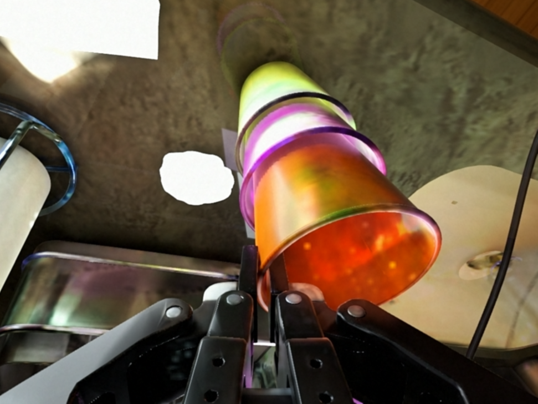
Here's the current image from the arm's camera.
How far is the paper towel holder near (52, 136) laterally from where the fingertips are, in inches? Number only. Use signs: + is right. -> -6.6
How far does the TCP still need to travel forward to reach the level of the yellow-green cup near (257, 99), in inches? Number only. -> 3.6
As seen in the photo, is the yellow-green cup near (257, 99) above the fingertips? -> yes
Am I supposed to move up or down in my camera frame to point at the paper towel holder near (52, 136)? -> up
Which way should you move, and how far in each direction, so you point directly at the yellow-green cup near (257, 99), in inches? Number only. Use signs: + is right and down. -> [+0.0, -2.8]
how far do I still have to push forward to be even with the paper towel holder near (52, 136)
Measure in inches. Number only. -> 5.5
